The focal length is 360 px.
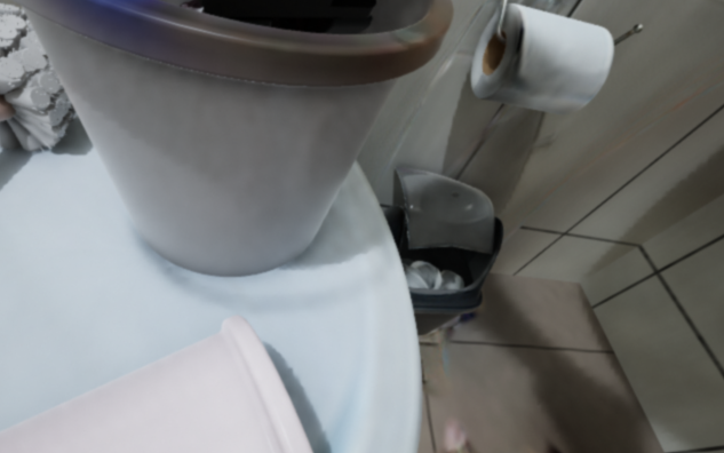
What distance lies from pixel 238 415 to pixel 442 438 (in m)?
0.625

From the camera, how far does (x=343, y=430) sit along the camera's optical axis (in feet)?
0.658

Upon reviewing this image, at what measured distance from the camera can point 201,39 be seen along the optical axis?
89mm

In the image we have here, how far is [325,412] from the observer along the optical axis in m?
0.203

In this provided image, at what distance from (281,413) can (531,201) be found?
67.3cm

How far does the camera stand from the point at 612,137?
0.562 metres

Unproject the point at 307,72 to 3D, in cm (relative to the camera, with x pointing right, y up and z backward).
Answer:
(-1.6, 4.5, -10.3)

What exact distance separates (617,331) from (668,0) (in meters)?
0.714

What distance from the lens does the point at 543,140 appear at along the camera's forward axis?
557mm

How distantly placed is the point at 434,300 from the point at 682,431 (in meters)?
0.594

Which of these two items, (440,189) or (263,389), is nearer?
(263,389)

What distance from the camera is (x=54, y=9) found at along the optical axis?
88 millimetres

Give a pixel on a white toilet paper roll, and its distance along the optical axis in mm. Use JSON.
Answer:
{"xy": [545, 64], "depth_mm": 347}

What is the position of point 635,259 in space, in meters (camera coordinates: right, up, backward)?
(0.623, -0.074, -0.831)

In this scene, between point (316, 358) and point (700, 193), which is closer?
point (316, 358)

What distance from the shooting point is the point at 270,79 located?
101 mm

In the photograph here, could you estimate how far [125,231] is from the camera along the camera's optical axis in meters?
0.229

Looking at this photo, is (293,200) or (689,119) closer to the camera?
(293,200)
